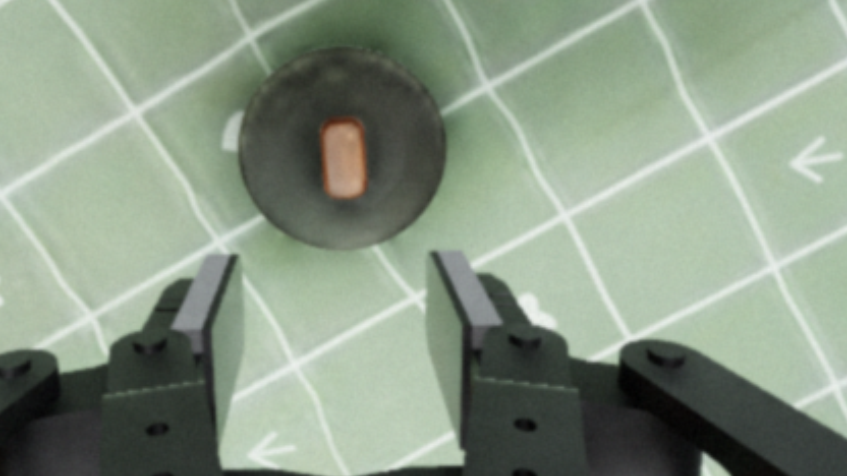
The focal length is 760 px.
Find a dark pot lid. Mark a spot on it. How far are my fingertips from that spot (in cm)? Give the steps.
Where the fingertips would meet: pixel (334, 307), depth ≈ 15.3 cm
Dark pot lid: pixel (302, 169), depth ≈ 21.2 cm
Ahead = object depth − fingertip depth = 21.2 − 15.3 = 5.9 cm
Right of the fingertips ≈ -0.8 cm
Down from the fingertips ≈ -2.5 cm
Distance = √(ahead² + right² + down²) = √(5.9² + (-0.8)² + (-2.5)²) = 6.5 cm
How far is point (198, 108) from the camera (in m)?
0.225
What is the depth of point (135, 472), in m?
0.076
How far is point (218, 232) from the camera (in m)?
0.233
